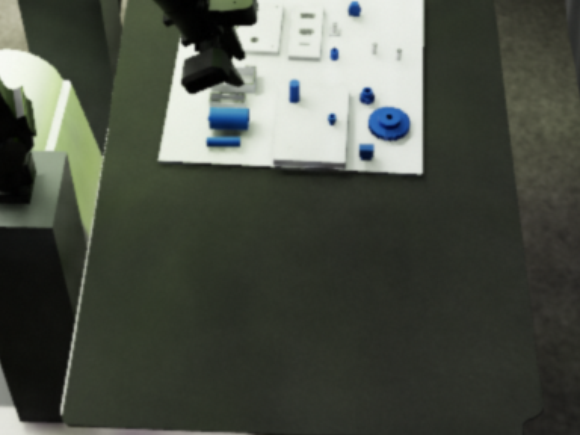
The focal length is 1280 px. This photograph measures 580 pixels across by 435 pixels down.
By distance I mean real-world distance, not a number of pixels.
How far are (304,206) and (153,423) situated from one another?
390 millimetres

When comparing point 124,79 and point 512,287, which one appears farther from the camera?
point 124,79

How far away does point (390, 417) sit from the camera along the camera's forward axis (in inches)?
63.51

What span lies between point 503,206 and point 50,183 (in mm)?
649

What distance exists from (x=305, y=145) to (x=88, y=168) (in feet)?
1.564

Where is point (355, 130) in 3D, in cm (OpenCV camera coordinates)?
(9.7, -12.9, 189.3)

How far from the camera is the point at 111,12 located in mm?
2240

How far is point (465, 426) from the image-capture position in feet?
5.265

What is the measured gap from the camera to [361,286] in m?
1.733

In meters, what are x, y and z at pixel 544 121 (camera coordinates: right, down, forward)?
(0.610, -0.230, 3.062)

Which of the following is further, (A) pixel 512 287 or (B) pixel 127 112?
(B) pixel 127 112

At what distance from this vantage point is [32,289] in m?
1.922

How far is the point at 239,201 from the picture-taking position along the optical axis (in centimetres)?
182.2

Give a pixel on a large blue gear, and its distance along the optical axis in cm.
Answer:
(396, 120), 187.8 cm

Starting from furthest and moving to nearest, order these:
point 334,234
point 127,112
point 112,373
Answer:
point 127,112 > point 334,234 > point 112,373

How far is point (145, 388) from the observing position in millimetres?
1640

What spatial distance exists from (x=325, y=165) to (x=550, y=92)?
142.0 cm

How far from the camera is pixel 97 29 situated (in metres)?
2.182
